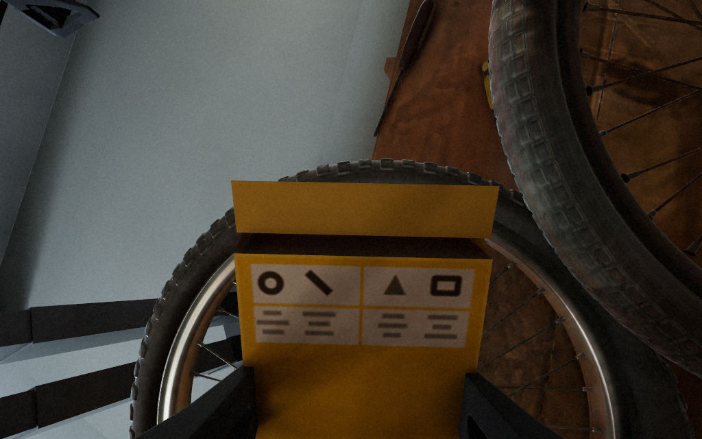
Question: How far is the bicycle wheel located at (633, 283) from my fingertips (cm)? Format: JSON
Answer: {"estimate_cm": 19.1}

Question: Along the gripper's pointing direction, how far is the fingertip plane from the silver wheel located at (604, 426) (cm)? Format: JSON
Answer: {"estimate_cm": 13.1}

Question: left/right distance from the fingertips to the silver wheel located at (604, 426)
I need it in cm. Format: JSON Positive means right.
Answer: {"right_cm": 21.8}

